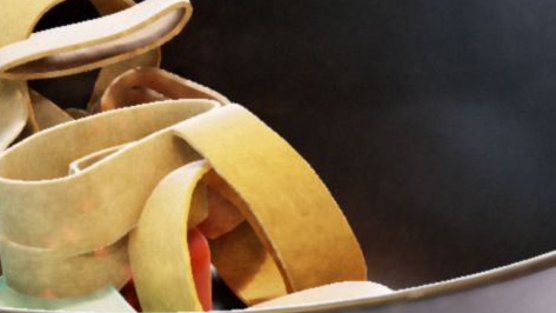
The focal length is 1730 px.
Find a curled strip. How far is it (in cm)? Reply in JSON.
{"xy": [310, 231], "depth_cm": 27.4}
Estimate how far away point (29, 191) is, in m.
0.264
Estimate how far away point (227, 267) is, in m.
0.307
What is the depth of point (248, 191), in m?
0.272
